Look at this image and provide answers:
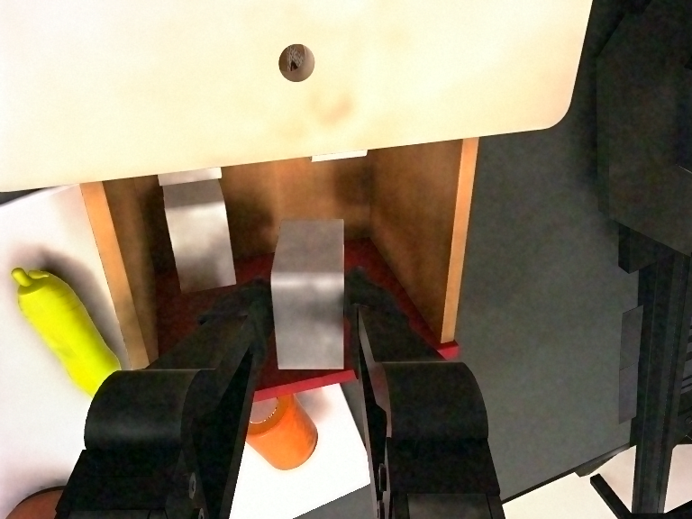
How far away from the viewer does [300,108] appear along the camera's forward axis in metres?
0.134

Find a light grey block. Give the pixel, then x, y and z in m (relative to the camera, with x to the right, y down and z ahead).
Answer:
[302,276], at (-0.013, 0.005, 0.162)

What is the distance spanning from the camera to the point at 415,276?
0.733 feet

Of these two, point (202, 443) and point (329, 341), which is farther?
point (329, 341)

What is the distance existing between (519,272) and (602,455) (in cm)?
24.6

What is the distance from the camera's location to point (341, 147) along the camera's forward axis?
0.142 m

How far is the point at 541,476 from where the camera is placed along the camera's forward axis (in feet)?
1.548

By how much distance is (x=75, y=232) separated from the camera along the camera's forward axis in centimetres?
24.1

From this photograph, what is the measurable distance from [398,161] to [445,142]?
43 mm

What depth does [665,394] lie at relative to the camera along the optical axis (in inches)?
16.79

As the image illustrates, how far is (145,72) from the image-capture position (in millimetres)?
120

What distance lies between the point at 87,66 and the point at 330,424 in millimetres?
279

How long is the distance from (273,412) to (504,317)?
15.7cm

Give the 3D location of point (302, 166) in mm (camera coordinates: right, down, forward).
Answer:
(-19, -41, 245)

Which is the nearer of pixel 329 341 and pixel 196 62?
pixel 196 62

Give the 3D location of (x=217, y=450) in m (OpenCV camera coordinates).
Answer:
(-0.033, 0.049, 0.144)

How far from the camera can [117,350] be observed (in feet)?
0.907

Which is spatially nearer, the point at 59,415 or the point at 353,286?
the point at 353,286
